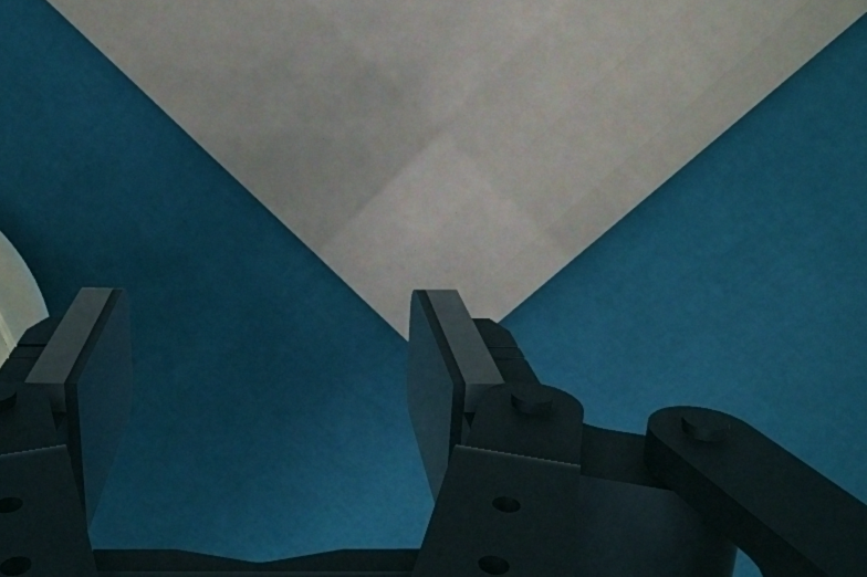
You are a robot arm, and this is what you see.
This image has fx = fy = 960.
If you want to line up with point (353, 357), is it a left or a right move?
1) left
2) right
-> 2)
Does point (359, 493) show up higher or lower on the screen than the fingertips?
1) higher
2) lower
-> 2)
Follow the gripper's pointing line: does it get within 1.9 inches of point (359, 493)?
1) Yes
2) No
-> 2)
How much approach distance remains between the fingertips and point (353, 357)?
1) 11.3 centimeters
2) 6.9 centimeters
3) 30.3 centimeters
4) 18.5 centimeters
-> 1)
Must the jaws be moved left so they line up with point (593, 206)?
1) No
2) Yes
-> 1)
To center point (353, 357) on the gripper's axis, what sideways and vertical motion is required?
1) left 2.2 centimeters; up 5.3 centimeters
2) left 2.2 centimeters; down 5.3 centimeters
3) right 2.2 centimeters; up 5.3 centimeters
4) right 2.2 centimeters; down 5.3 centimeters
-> 4)
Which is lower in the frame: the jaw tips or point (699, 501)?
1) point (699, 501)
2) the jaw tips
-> 1)
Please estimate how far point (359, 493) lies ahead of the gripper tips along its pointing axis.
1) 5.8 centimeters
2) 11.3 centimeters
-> 2)
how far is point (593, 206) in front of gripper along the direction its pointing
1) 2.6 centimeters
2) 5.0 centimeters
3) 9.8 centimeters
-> 3)
